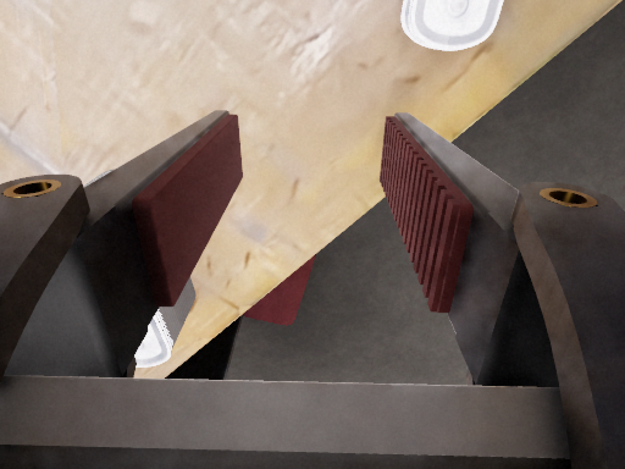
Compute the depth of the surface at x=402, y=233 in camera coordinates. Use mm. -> 92mm.
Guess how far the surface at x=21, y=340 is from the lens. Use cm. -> 5.1cm.
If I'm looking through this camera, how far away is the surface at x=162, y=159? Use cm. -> 7.3cm.
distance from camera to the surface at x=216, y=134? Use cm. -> 9.5cm.
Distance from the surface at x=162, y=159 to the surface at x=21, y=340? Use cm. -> 3.8cm.
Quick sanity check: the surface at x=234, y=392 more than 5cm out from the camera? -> Nope.
